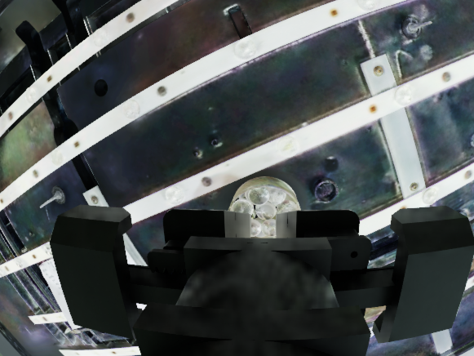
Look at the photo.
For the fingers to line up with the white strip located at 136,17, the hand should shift ten centimetres left.
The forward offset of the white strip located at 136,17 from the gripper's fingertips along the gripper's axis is one centimetre.
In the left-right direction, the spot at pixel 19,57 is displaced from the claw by twenty-four centimetres left.
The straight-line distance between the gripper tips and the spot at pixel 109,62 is seventeen centimetres.
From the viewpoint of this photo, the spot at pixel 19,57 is twenty centimetres away.
